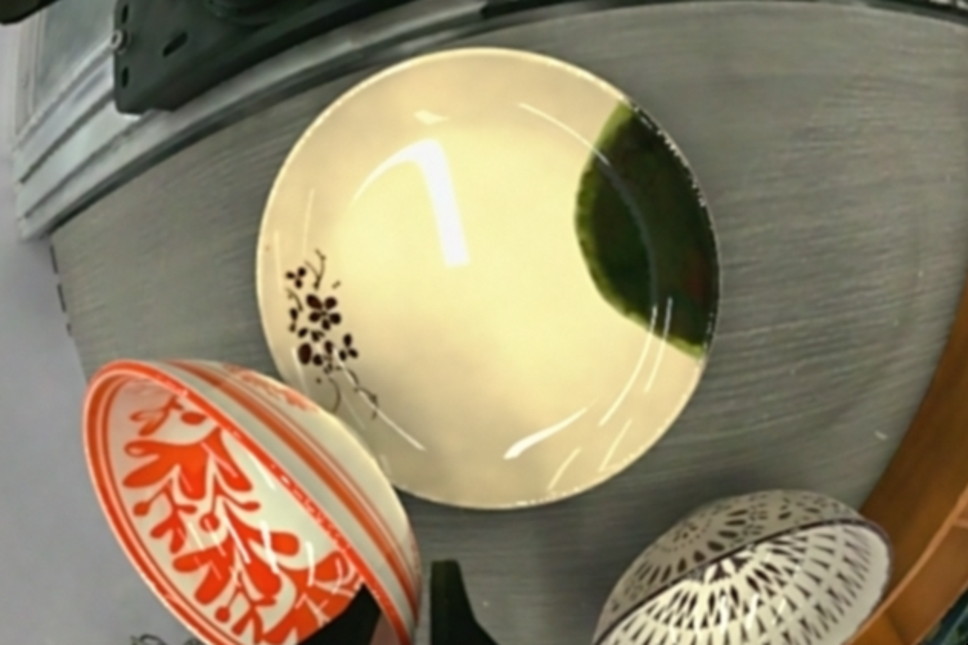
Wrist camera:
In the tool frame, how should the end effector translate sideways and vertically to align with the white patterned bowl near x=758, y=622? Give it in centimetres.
The in-plane displacement from the gripper axis to the white patterned bowl near x=758, y=622 amounts to 14.5 centimetres to the right and 6.0 centimetres down.

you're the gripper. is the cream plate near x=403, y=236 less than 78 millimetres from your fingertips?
no

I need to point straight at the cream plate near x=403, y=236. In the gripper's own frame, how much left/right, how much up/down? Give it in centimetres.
To center the cream plate near x=403, y=236 on the tool axis, the gripper moves 0.4 centimetres to the left and 10.3 centimetres up.

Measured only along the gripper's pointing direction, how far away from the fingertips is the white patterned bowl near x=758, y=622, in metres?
The forward distance from the fingertips along the tool axis to the white patterned bowl near x=758, y=622 is 0.027 metres.

